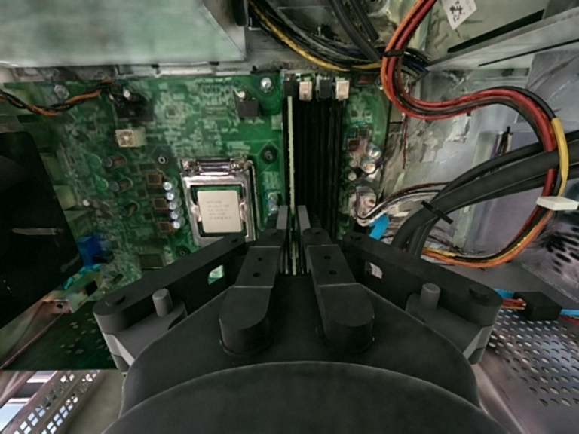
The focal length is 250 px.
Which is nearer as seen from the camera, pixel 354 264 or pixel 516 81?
pixel 354 264

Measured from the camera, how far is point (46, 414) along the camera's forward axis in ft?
0.581

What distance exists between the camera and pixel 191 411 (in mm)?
26

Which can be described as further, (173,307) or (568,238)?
(568,238)

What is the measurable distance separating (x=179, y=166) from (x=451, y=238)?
0.225 m

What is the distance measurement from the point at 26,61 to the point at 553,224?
0.384 metres

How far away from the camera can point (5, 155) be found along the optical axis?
129 millimetres

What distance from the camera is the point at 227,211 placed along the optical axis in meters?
0.181

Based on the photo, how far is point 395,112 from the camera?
17.0cm

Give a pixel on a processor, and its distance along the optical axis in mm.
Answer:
(219, 200), 178 mm

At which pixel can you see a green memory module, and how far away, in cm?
(290,114), 12.4 cm

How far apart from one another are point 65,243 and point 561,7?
0.256m

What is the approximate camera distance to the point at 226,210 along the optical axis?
7.11 inches

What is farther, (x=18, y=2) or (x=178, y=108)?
(x=178, y=108)

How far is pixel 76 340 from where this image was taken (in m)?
0.167

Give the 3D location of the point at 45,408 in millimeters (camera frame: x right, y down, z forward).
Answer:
(-175, 137, 177)

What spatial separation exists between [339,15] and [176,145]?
124 mm

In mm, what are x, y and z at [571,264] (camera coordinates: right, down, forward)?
(220, 37, 192)

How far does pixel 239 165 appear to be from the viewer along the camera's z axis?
0.168 m
